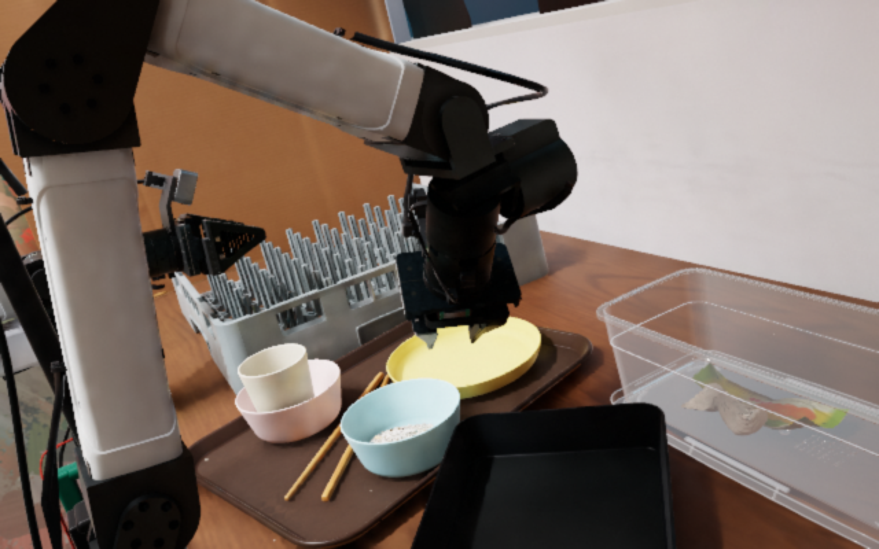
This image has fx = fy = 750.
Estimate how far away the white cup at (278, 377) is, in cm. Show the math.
Actual size ~ 6.9 cm
Opposite edges: (244, 387), (308, 369)
Apparent size = sqrt((308 - 244)**2 + (387 - 369)**2) = 66 px
Depth = focal length * actual size / apparent size = 750 * 6.9 / 66 = 78.4 cm
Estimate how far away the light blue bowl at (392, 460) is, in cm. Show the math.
Actual size ~ 11.4 cm
Opposite edges: (356, 452), (459, 400)
Apparent size = sqrt((459 - 356)**2 + (452 - 400)**2) = 115 px
Depth = focal length * actual size / apparent size = 750 * 11.4 / 115 = 74.3 cm
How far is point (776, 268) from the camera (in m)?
0.932
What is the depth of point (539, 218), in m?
1.355
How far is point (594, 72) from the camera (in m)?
1.096
